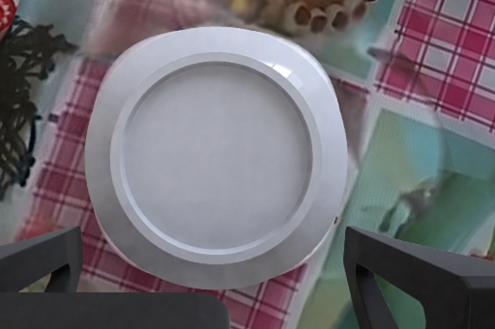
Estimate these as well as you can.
how wide the white square bowl at pixel (249, 121) is in centimetres? Just the number.
8.8

